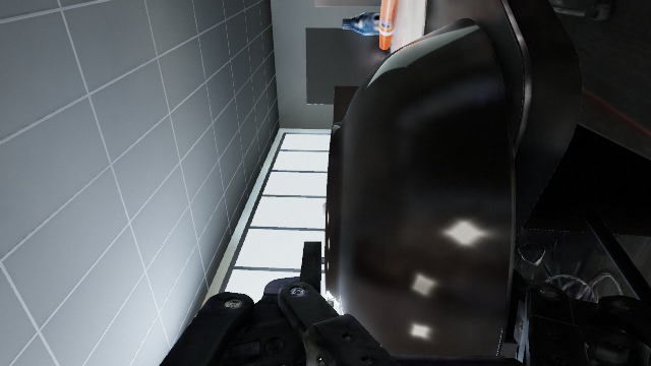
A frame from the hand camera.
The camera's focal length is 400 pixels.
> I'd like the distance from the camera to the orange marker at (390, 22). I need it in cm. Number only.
37.9
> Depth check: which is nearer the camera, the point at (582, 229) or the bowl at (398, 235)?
bowl at (398, 235)
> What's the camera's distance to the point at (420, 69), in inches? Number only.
6.2
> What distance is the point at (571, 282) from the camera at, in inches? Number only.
53.8
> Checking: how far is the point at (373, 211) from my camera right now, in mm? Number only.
147
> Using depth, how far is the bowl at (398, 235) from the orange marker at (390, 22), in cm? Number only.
29.8
